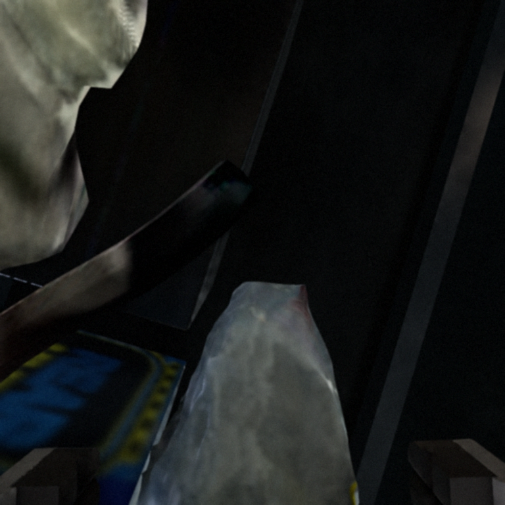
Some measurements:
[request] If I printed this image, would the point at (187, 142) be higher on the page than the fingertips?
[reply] Yes.
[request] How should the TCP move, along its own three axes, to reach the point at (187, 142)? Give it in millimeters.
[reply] 20 mm left, then 90 mm up, then 8 mm forward.
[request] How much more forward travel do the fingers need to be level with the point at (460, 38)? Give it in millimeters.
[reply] ~190 mm.
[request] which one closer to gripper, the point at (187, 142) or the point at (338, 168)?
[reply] The point at (187, 142).
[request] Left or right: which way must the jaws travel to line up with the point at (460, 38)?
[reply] Right.
